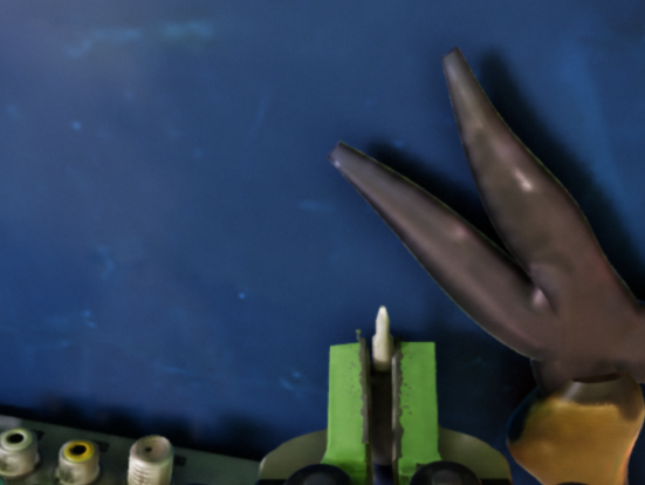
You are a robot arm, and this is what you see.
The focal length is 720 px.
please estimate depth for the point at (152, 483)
approximately 6.4 inches

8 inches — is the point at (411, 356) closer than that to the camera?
yep

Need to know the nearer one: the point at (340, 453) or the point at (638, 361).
the point at (340, 453)

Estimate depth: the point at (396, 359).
approximately 5.8 inches

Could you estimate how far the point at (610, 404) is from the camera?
approximately 5.9 inches

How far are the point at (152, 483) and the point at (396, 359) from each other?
approximately 2.4 inches

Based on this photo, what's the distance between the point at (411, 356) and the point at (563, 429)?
approximately 1.5 inches

